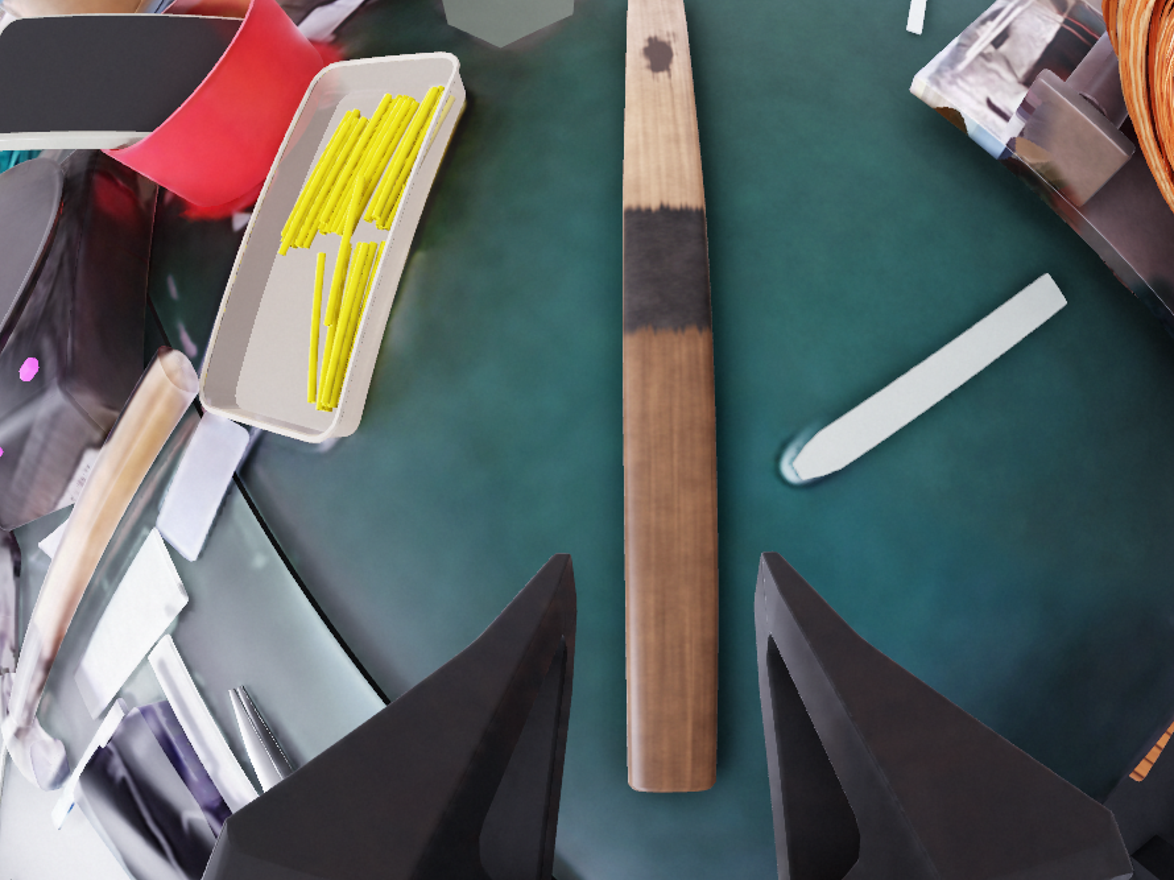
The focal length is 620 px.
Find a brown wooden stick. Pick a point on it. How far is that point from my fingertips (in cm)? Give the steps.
Where the fingertips would meet: at (666, 578), depth ≈ 10.9 cm
Brown wooden stick: at (672, 195), depth ≈ 18.5 cm
Ahead = object depth − fingertip depth = 18.5 − 10.9 = 7.6 cm
Right of the fingertips ≈ 0.6 cm
Down from the fingertips ≈ -10.0 cm
Straight-line distance = √(ahead² + right² + down²) = √(7.6² + 0.6² + (-10.0)²) = 12.6 cm
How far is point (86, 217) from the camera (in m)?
0.19
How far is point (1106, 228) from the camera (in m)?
0.14
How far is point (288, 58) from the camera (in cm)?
20.2
